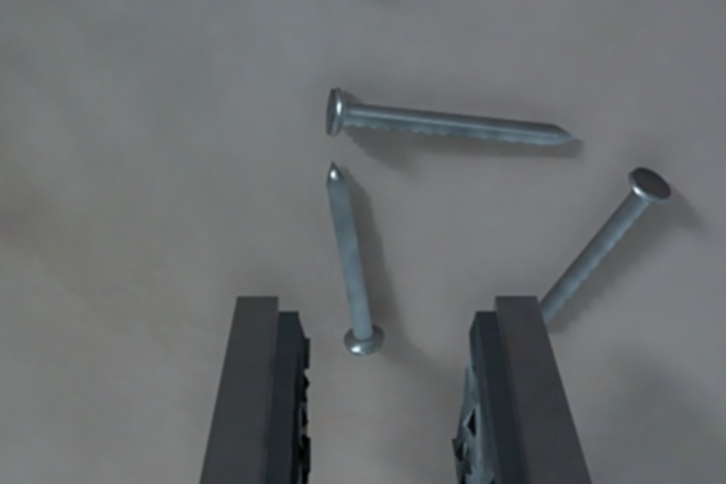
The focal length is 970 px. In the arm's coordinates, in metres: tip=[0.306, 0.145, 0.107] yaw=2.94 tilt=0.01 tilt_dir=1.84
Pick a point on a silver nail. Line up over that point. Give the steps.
Silver nail: at (372, 341)
Where the gripper would land: (380, 310)
Error right in the picture ≈ -0.001 m
Error up in the picture ≈ -0.001 m
Picture right, in the arm's axes = (cos(yaw), sin(yaw)) = (cos(2.94), sin(2.94)) = (-0.980, 0.200)
Picture up, in the arm's axes = (-sin(yaw), cos(yaw)) = (-0.200, -0.980)
Move = error right × picture right + error up × picture up = -0.001 × (-0.980, 0.200) + (-0.001) × (-0.200, -0.980) = (0.001, 0.001) m
Target = tip + move = (0.306, 0.145) + (0.001, 0.001) = (0.307, 0.146) m
Length of the move = √(0.001² + 0.001²) = 0.001 m
Lined up before the move (within 0.02 m)? 0.001 < 0.02, so yes
